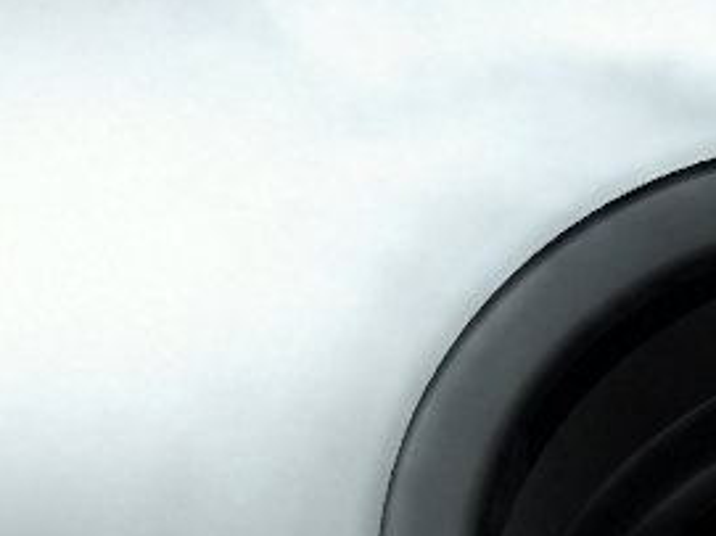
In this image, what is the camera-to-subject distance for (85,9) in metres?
0.198

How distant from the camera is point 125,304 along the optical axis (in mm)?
206

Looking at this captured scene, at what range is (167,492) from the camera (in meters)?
0.211

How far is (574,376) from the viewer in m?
0.339

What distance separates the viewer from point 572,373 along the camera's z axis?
339 mm

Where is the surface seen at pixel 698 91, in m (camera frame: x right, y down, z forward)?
(0.040, -0.021, 0.196)

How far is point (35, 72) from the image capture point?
0.200m

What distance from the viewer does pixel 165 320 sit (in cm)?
20.6

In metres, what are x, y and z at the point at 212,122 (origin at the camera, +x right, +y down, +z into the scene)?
(-0.017, -0.017, 0.201)

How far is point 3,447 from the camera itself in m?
0.211

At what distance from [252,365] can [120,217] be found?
0.023m

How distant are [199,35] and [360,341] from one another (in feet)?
0.133

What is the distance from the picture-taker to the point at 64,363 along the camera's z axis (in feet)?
0.683

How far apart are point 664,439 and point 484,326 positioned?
0.068 m

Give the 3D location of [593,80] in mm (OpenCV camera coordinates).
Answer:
(27, -22, 196)

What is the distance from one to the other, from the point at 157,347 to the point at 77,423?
0.014 meters
